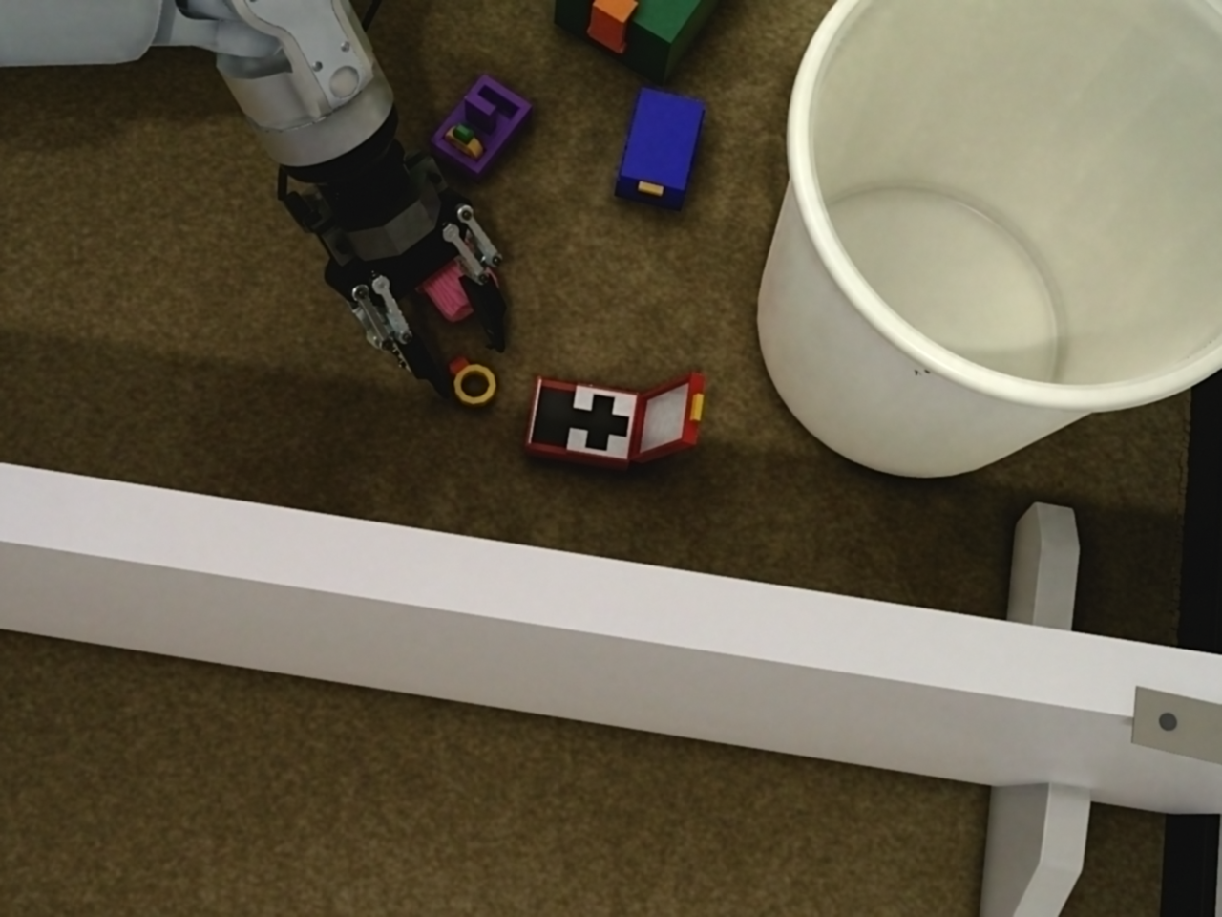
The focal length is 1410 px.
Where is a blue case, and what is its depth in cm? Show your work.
Pixel: (663, 150)
Edge pixels: (647, 203), (673, 94)
Apparent size = √((673 - 647)² + (203 - 94)²) = 112 px
Actual size ≈ 7.3 cm
Depth = focal length × actual size / apparent size = 1410 × 7.3 / 112 = 91.9 cm
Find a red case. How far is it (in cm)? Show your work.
Pixel: (577, 436)
Edge pixels: (613, 388), (615, 469)
Apparent size = √((615 - 613)² + (469 - 388)²) = 81 px
Actual size ≈ 5.2 cm
Depth = focal length × actual size / apparent size = 1410 × 5.2 / 81 = 90.5 cm
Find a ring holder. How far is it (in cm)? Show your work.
Pixel: (493, 108)
Edge pixels: (451, 166), (510, 91)
Apparent size = √((510 - 451)² + (166 - 91)²) = 95 px
Actual size ≈ 6.5 cm
Depth = focal length × actual size / apparent size = 1410 × 6.5 / 95 = 96.5 cm
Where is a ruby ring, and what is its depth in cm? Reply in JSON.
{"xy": [462, 365], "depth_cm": 90.3}
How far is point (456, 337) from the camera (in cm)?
91.7
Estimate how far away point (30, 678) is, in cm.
84.2
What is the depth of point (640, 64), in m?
0.963
